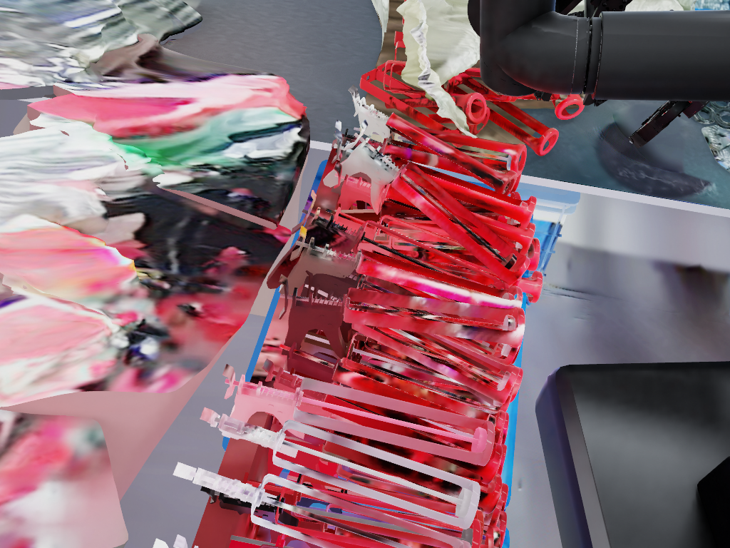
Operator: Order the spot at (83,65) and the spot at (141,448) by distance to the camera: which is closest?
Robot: the spot at (141,448)
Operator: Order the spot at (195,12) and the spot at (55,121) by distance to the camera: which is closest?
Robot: the spot at (55,121)
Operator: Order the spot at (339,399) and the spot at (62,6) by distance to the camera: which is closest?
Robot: the spot at (339,399)
